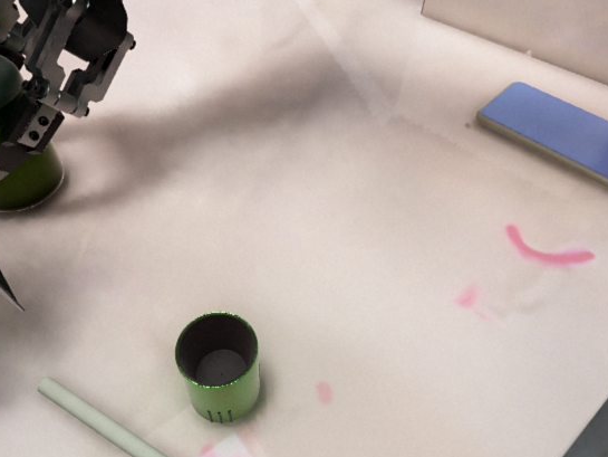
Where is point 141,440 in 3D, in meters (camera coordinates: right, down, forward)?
(-0.074, 0.096, 0.205)

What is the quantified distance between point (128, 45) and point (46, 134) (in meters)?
0.068

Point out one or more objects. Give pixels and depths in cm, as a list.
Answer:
- blue rectangular slab (590, 141): 36.5 cm
- green cylindrical container (215, 362): 22.1 cm

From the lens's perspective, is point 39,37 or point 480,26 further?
point 480,26

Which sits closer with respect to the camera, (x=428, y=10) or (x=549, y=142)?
(x=549, y=142)

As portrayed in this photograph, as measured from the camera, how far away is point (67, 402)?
21.3 centimetres

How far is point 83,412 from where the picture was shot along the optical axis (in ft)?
0.690

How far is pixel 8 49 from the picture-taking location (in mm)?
283

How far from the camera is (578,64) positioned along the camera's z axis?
17.22 inches

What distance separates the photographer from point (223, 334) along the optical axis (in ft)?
0.713

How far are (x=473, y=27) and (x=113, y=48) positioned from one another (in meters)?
0.376

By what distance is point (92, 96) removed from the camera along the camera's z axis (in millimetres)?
250

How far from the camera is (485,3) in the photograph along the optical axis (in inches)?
18.00

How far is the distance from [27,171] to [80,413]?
0.152 meters

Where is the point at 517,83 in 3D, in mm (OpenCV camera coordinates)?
(188, -128, 413)

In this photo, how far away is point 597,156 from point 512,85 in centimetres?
9.9

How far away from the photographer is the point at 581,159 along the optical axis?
35.0cm
